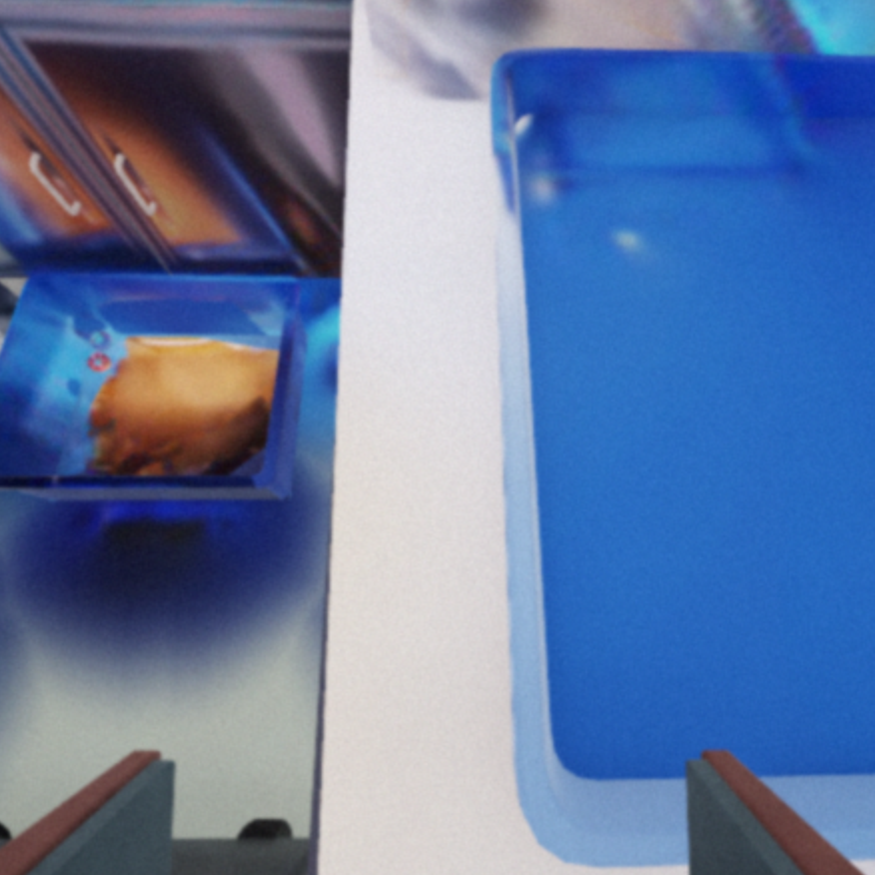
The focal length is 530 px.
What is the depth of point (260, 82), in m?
0.594
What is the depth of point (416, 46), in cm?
30.6
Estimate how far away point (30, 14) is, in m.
0.527
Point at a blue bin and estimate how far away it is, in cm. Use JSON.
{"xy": [62, 310], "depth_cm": 92.9}
